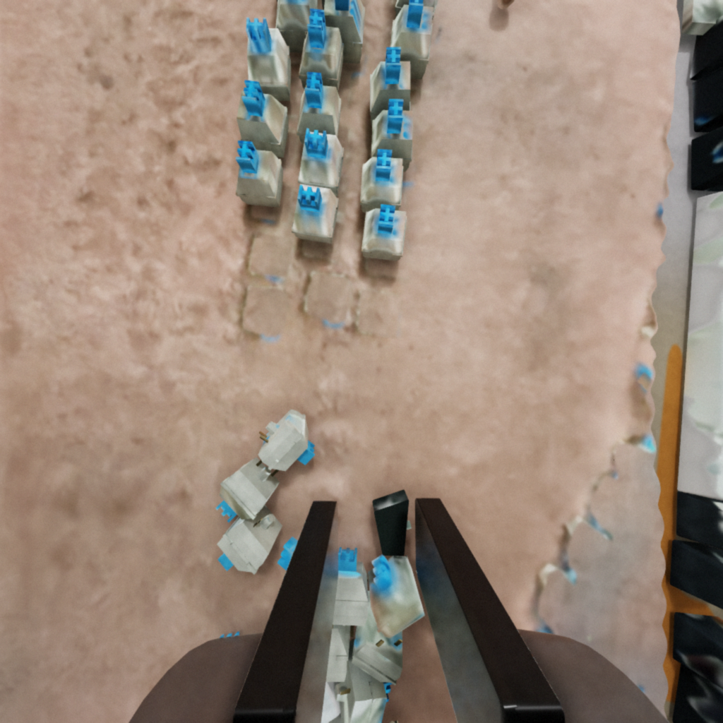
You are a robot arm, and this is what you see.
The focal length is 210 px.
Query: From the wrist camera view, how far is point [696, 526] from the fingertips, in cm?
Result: My estimate: 11.7 centimeters.
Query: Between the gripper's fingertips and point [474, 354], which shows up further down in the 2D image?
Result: In the 2D image, the gripper's fingertips appear further down.
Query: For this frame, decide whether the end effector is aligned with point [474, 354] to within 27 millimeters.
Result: no
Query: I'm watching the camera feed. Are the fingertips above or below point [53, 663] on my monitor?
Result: In the picture, the fingertips are above point [53, 663].
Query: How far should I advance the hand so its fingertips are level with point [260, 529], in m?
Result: Close to 0.009 meters.
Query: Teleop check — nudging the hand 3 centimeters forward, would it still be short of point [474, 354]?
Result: no
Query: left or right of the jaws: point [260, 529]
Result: From what I can see, left.
